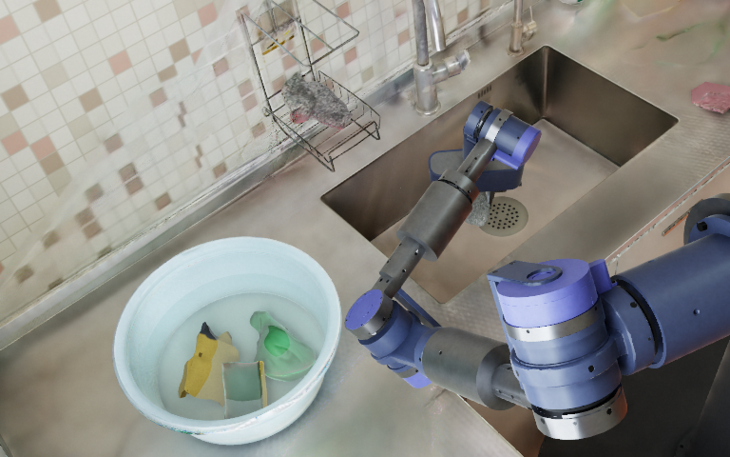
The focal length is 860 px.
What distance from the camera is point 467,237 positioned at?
1808mm

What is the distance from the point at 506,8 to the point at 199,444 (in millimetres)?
1155

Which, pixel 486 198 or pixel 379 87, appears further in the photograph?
pixel 379 87

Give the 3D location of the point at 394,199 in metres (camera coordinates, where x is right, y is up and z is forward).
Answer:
(0.064, 0.062, 1.817)

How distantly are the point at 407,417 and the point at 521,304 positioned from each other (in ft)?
1.872

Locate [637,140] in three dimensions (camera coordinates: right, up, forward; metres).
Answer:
(0.574, 0.185, 1.804)

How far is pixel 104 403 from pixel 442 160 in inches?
27.21

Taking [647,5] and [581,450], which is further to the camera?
[647,5]

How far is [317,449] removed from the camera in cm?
131.4

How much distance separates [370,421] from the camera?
1.335 meters

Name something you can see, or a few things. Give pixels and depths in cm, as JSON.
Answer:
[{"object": "metal tap spout", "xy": [424, 64], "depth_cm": 168.0}, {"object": "wire rack", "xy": [265, 47], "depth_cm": 151.7}, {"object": "small metal tap", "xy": [518, 4], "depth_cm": 176.4}, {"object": "light blue plastic basin", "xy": [165, 303], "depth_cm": 142.9}]

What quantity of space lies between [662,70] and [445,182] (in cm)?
74.8

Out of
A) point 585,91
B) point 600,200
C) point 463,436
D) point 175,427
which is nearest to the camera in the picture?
point 175,427

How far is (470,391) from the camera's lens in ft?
3.251

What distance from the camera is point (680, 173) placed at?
5.209 ft

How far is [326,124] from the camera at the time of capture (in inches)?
61.33

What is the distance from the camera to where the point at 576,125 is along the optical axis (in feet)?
6.353

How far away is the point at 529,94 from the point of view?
1935mm
